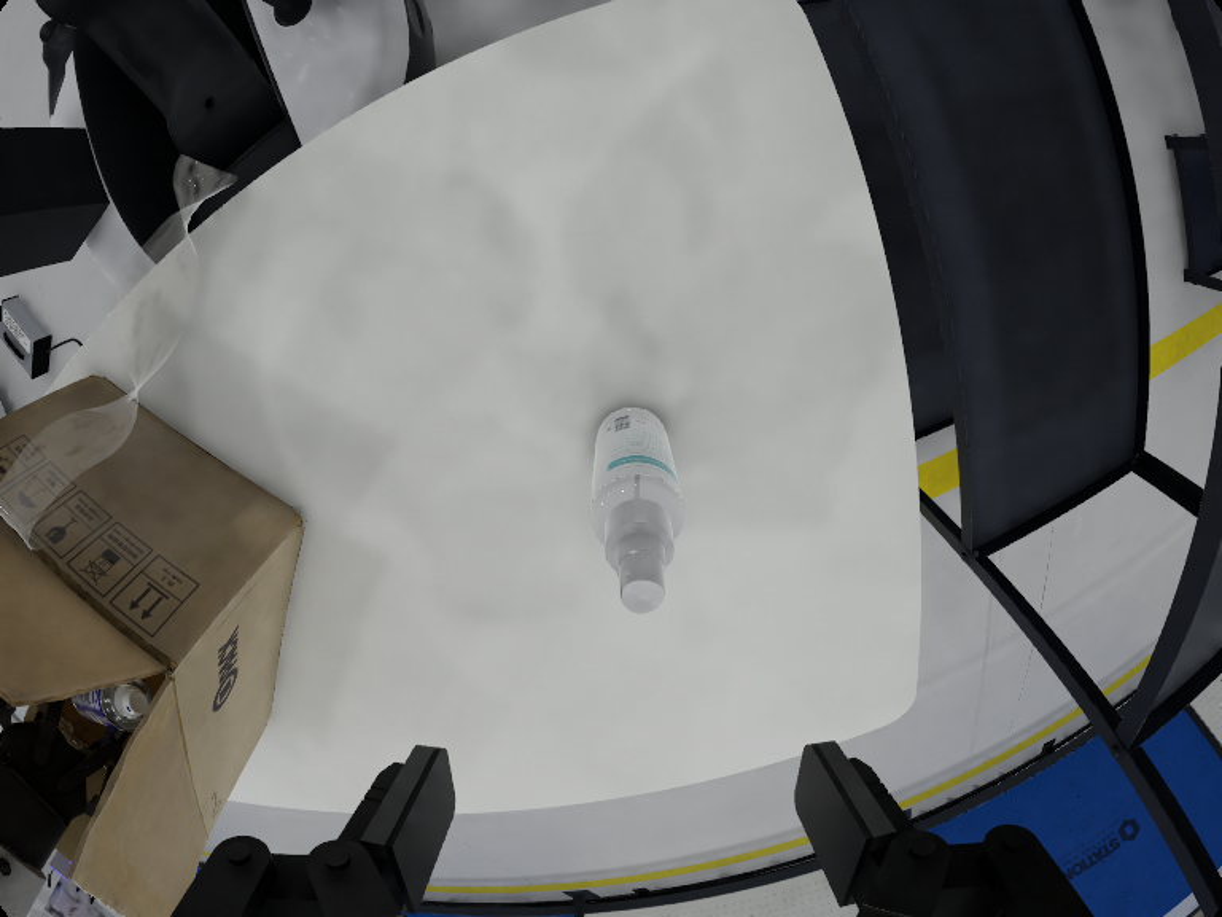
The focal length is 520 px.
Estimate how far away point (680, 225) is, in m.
0.245
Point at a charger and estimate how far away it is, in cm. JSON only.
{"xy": [31, 339], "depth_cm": 74.0}
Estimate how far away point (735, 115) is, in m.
0.220
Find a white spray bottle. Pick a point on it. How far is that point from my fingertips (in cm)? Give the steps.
Where the fingertips would meet: at (626, 770), depth ≈ 11.3 cm
White spray bottle: at (630, 470), depth ≈ 20.9 cm
Ahead = object depth - fingertip depth = 20.9 - 11.3 = 9.6 cm
Right of the fingertips ≈ 0.4 cm
Down from the fingertips ≈ -7.2 cm
Distance = √(ahead² + right² + down²) = √(9.6² + 0.4² + (-7.2)²) = 12.0 cm
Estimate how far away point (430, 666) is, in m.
0.371
